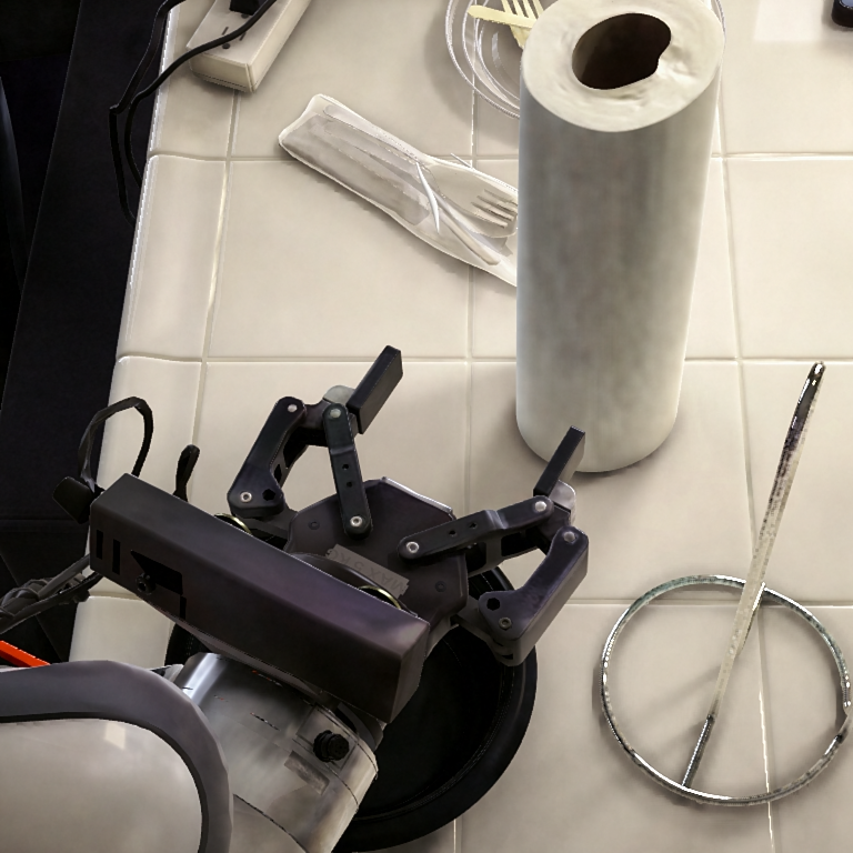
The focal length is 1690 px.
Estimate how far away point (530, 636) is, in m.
0.685
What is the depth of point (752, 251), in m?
1.007
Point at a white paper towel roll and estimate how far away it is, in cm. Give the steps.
Position in the image: (588, 192)
Opposite edges: (517, 233), (700, 237)
Apparent size = √((700 - 517)² + (237 - 233)²) = 183 px
Actual size ≈ 8.6 cm
Depth = focal length × actual size / apparent size = 1690 × 8.6 / 183 = 79.4 cm
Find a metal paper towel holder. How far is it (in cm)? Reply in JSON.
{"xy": [769, 531], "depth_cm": 67.9}
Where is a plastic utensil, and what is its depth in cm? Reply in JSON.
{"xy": [511, 18], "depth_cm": 109.6}
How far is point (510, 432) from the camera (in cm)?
94.9
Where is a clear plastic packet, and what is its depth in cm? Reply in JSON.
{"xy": [470, 226], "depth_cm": 101.1}
